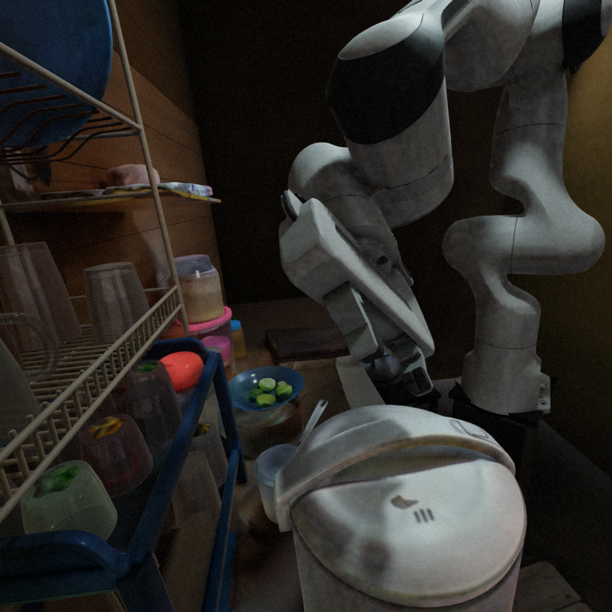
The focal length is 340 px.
Which is nearer to us in this shot, the wire dish rack @ (8, 52) or pixel (455, 462)?
wire dish rack @ (8, 52)

Which is nearer to us in this shot, pixel (427, 475) or pixel (568, 56)?
pixel (427, 475)

Which is nearer to us in this shot, pixel (423, 19) or pixel (224, 332)?
pixel (423, 19)

Which is nearer to us in this shot, pixel (278, 206) or pixel (150, 314)?
pixel (150, 314)

